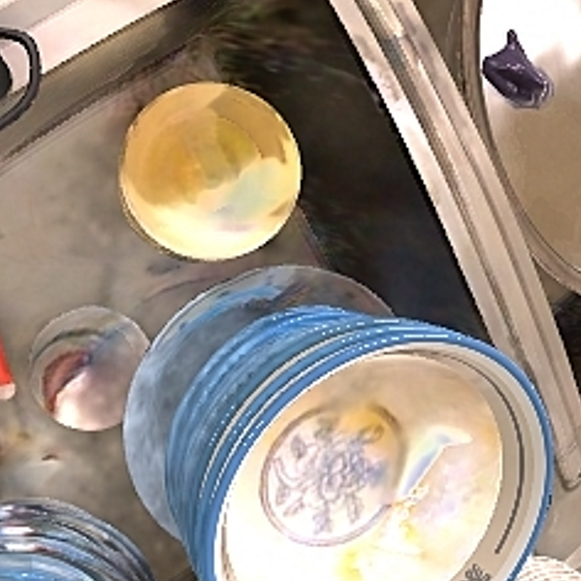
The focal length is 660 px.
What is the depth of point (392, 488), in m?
0.41
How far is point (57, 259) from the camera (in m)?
0.50
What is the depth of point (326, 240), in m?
0.53
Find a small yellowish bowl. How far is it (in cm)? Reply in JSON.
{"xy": [217, 166], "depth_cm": 44.3}
